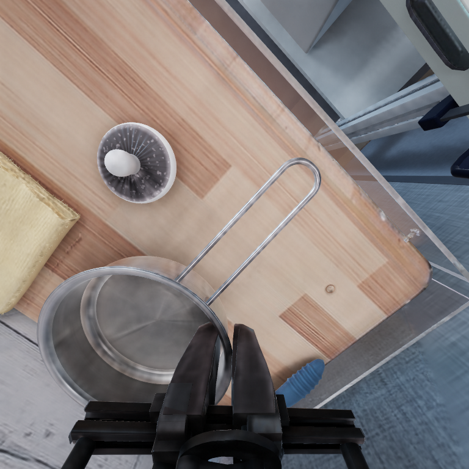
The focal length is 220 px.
Input: move needed by the fingertips to reach the toy mushroom at (x=131, y=163), gripper frame
Output: 0.047 m left, 0.093 m up and 0.017 m forward
